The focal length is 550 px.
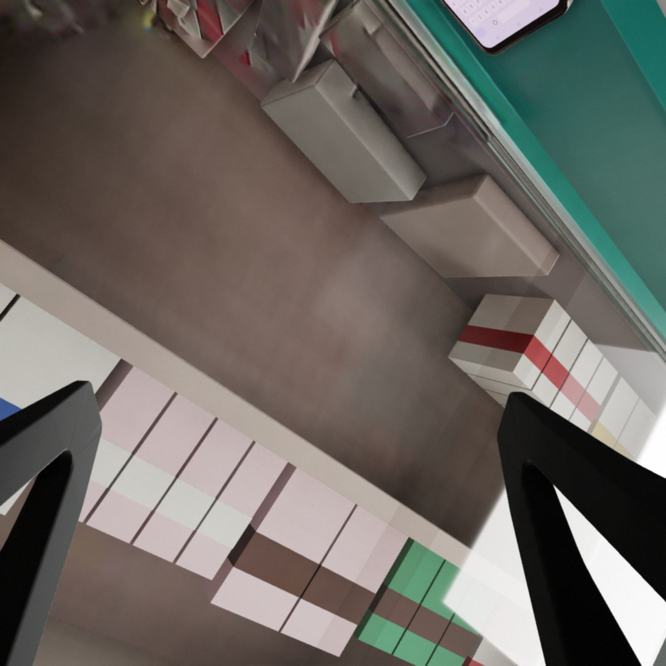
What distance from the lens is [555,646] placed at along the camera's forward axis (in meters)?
0.097

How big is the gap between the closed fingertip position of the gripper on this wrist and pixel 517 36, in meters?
0.348

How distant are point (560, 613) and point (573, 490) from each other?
24 millimetres

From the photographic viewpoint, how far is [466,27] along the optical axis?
380mm

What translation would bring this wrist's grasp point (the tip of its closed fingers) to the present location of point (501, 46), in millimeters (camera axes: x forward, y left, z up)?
(257, -123, 215)

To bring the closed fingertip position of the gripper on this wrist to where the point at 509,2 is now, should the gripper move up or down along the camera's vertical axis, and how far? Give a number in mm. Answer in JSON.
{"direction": "up", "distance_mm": 225}

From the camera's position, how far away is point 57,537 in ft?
0.336

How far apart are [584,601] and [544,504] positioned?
0.017 metres

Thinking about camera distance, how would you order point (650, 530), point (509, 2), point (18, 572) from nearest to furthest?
point (650, 530) < point (18, 572) < point (509, 2)

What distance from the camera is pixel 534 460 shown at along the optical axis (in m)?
0.105

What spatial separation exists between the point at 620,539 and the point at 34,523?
9.9cm

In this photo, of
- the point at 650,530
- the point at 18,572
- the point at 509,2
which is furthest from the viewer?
the point at 509,2

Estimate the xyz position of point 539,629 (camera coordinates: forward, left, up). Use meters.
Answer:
(0.103, -0.039, -0.056)

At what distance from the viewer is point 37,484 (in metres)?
0.105

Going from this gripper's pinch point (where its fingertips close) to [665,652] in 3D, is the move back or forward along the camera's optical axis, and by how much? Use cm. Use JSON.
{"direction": "forward", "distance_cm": 53.5}

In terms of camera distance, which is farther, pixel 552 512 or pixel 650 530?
pixel 552 512

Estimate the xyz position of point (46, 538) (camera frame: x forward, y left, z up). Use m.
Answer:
(0.099, 0.052, -0.037)

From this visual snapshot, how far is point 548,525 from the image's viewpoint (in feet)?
0.345

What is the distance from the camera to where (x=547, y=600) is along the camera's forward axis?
0.100m

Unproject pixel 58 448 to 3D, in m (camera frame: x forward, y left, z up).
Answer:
(0.100, 0.051, -0.021)

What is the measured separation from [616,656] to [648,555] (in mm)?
34

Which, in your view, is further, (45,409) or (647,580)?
(45,409)

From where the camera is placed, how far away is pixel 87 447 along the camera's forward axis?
11.3 cm

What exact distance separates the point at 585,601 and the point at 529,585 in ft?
0.036

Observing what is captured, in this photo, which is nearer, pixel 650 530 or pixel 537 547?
pixel 650 530

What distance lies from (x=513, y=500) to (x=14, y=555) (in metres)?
0.096

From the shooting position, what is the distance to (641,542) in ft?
0.241
